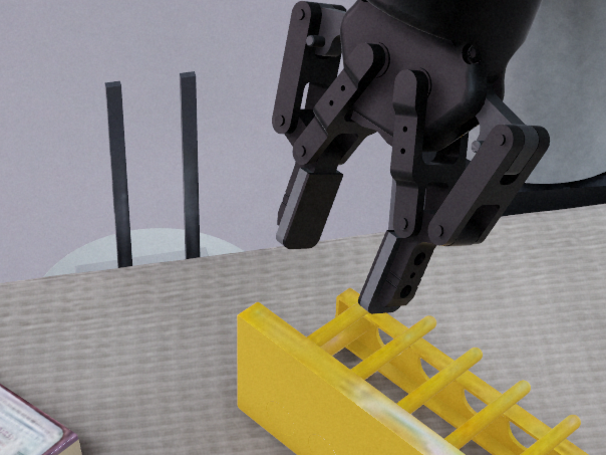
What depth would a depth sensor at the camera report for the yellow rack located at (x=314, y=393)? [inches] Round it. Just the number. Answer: 31
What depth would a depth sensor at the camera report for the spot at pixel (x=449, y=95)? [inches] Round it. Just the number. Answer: 26
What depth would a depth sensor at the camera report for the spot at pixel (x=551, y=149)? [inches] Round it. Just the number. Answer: 39
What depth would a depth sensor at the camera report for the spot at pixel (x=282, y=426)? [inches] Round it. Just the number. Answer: 33
